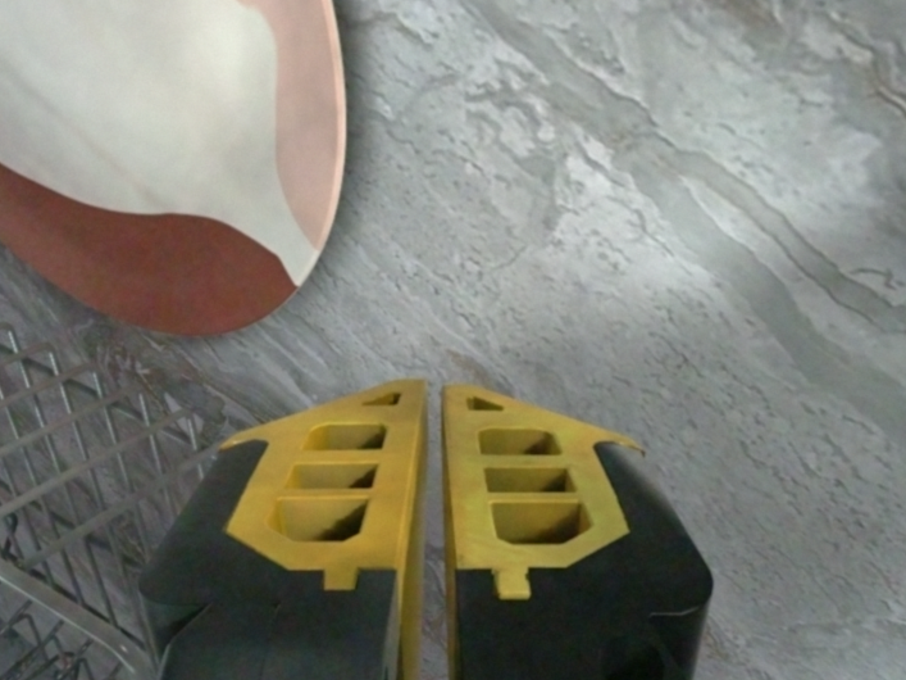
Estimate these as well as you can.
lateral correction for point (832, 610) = right
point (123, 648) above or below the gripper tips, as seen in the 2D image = below
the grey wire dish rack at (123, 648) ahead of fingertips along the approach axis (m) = 0.025
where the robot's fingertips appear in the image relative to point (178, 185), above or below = below
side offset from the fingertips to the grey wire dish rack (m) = left 0.078
